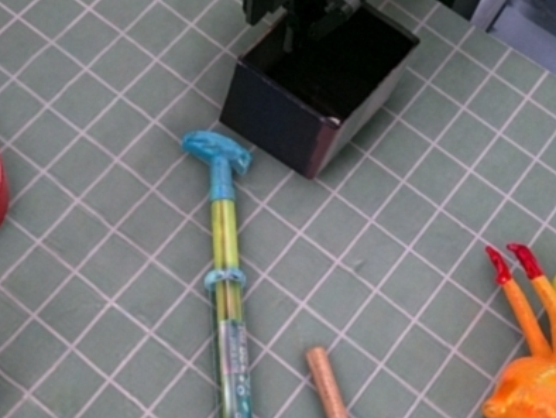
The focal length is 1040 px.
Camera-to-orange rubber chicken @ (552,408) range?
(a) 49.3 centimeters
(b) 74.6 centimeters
b
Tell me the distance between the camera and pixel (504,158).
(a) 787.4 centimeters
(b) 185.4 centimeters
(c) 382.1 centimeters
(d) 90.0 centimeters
d
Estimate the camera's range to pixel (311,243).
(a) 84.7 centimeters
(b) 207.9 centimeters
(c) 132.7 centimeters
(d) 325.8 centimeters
a
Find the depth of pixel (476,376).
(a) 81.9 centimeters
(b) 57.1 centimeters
a
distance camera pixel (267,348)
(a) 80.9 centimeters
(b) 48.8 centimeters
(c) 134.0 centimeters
a
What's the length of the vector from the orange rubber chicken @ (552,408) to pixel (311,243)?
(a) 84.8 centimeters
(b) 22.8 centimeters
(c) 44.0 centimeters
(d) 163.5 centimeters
b
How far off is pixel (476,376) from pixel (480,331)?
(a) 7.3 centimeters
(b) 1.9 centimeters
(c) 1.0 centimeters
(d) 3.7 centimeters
d
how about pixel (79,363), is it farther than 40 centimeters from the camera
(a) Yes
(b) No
a
